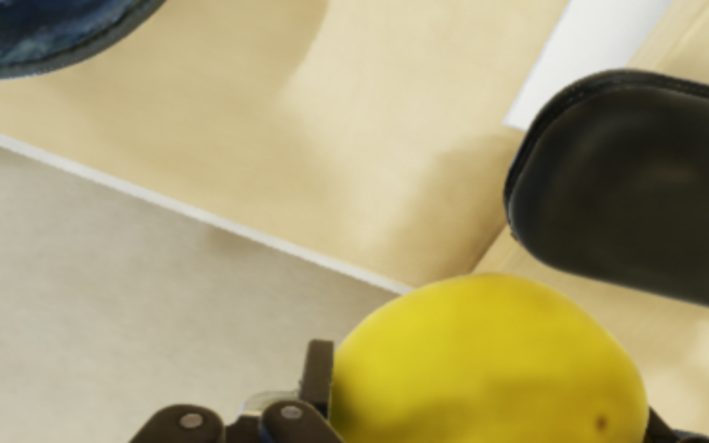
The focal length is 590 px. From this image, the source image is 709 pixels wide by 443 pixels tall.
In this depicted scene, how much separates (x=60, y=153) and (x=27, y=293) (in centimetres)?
13.5

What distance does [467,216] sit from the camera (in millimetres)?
251

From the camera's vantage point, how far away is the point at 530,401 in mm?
113

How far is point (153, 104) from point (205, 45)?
0.036m

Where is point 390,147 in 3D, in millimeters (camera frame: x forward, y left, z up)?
(235, -14, 29)

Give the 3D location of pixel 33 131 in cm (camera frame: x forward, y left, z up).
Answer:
(24.5, 13.8, 3.9)

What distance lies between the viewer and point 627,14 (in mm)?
196

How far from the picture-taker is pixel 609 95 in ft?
0.496

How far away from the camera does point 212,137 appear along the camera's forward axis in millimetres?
239

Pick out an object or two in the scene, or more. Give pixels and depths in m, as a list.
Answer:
- black glasses case [702,162]: 0.148 m

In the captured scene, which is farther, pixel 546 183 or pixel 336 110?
pixel 336 110

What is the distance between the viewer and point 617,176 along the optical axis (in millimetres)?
153

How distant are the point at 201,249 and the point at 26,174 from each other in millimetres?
137

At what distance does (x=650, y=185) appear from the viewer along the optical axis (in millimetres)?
153

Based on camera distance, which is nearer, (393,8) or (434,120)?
(393,8)

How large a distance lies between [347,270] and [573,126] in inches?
5.72

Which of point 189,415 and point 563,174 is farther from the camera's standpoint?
point 563,174

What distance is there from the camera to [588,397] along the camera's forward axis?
0.117m
